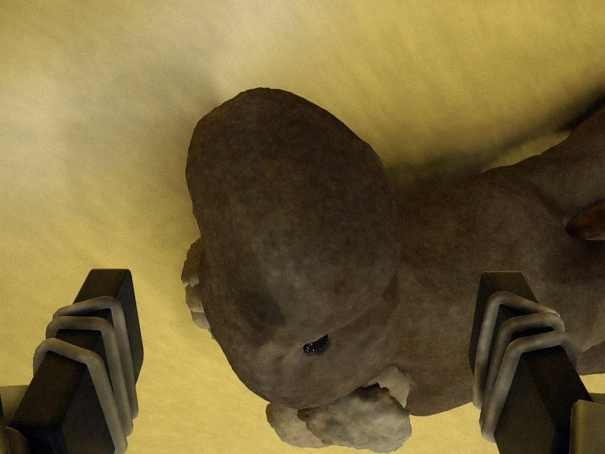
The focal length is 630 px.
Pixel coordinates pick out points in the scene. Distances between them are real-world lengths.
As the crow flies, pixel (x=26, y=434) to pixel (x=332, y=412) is 3.0 inches.
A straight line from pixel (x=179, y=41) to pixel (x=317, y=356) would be 3.3 inches long.
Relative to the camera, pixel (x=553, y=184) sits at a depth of 7.6 inches.
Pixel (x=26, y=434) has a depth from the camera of 3.1 inches.
